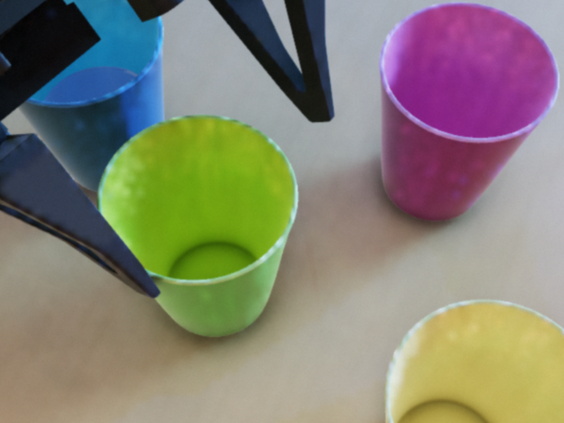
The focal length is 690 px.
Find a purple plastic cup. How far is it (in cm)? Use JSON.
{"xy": [447, 56], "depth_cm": 33.1}
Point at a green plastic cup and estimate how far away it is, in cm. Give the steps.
Location: (202, 178)
Endpoints: (154, 124), (267, 300)
Size in pixels = sqrt((267 - 154)^2 + (300 - 124)^2) = 209 px
True size: about 8.7 cm
Distance = focal length * true size / size in pixels = 690 * 8.7 / 209 = 28.7 cm
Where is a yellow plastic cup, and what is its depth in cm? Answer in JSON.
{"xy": [514, 409], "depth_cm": 29.1}
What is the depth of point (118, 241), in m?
0.224
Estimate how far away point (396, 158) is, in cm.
32.0
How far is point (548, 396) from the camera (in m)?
0.266
